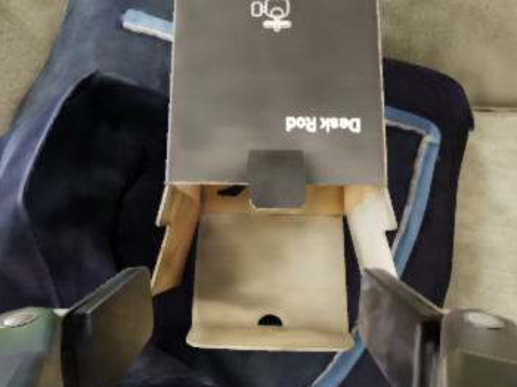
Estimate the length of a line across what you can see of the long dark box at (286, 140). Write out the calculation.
Real span ≈ 8.6 cm
Edge pixels: (168, 140), (385, 140)
Span in pixels = 385 − 168 = 217 px
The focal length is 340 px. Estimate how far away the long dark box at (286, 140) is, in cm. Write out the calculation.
Depth = focal length × real span / span in pixels = 340 × 8.6 / 217 = 13.5 cm
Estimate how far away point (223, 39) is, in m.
0.139
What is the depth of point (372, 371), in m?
0.230
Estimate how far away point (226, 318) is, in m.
0.180
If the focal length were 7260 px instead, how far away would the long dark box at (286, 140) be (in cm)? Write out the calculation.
Depth = focal length × real span / span in pixels = 7260 × 8.6 / 217 = 287.7 cm
